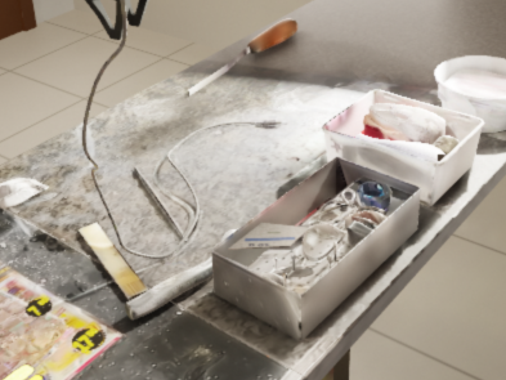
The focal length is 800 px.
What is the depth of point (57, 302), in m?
0.748
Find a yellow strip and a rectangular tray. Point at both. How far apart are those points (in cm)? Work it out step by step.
Yellow strip: pixel (125, 282), depth ≈ 76.7 cm
Rectangular tray: pixel (300, 318), depth ≈ 68.1 cm
Offset in the image plane ≈ 16.1 cm
Depth offset = 76.7 - 68.1 = 8.6 cm
Straight-line distance = √(offset in the image plane² + depth offset²) = √(16.1² + 8.6²) = 18.3 cm
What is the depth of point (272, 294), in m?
0.693
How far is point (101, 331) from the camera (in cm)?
71.0
